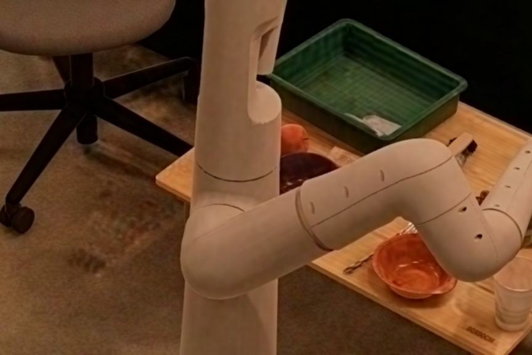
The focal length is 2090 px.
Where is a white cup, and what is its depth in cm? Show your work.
Pixel: (512, 299)
Endpoints: (498, 325), (526, 257)
Size in pixels = sqrt((526 - 498)^2 + (325 - 257)^2) = 74 px
True size ≈ 13.4 cm
Depth = focal length * true size / size in pixels = 2090 * 13.4 / 74 = 378.5 cm
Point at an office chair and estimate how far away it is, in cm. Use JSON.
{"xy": [124, 24], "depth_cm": 431.0}
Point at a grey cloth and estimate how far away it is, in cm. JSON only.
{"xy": [383, 130], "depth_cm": 417.9}
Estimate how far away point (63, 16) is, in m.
4.319
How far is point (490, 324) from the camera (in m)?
3.768
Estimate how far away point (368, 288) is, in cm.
382.9
